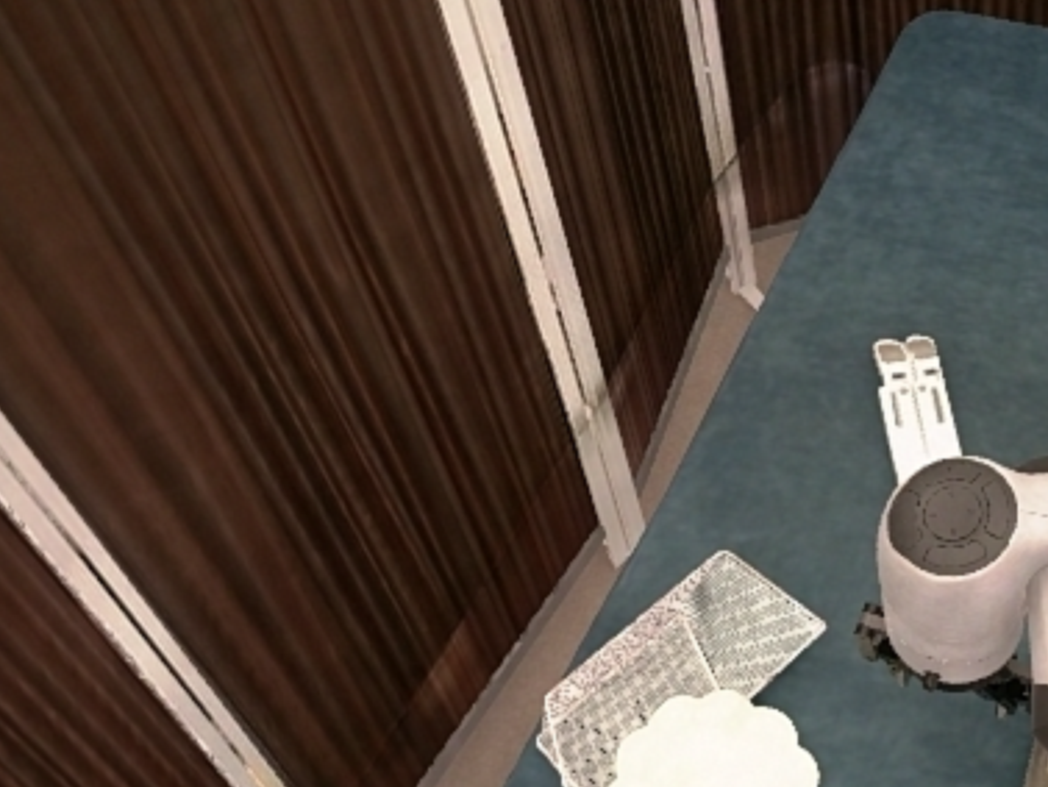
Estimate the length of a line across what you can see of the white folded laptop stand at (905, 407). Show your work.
True span ≈ 6.4 cm
Opposite edges: (881, 413), (947, 399)
Span in the image = √((947 − 881)² + (413 − 399)²) = 67 px
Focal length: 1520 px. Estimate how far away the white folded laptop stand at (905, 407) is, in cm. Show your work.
Distance from the camera = focal length × true span / span in the image = 1520 × 6.4 / 67 = 145.2 cm
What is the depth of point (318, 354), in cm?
150.2
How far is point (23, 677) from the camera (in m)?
1.180
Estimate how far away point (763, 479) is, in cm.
141.5
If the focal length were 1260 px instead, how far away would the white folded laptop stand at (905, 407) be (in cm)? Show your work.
Distance from the camera = focal length × true span / span in the image = 1260 × 6.4 / 67 = 120.4 cm
